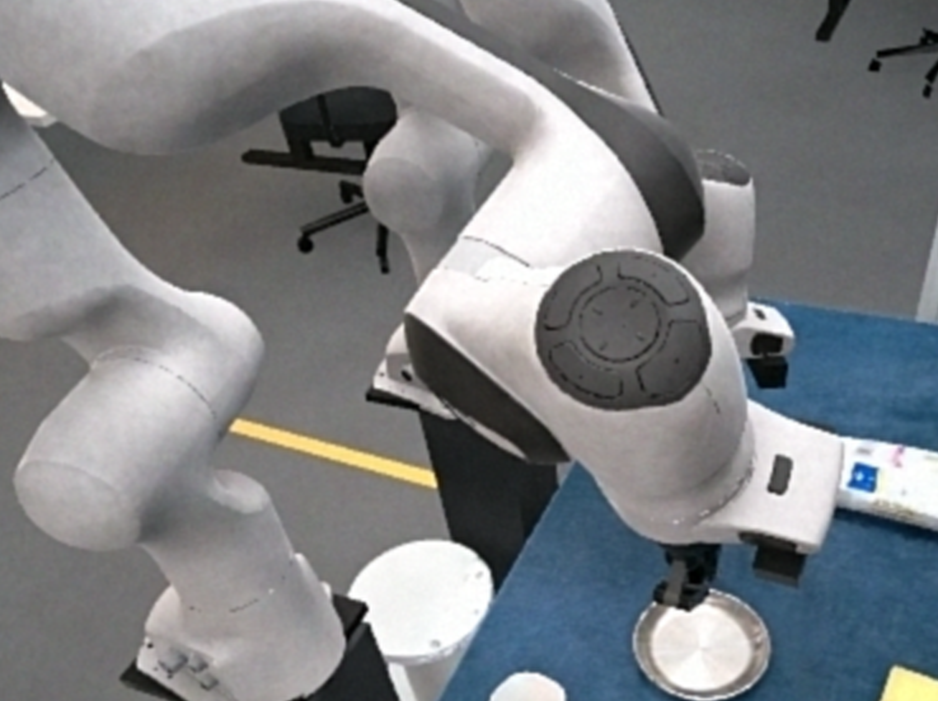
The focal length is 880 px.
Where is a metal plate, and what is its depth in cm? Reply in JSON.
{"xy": [690, 648], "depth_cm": 90.8}
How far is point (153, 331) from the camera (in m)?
0.670
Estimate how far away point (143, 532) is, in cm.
64.9
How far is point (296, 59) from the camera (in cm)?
41.9
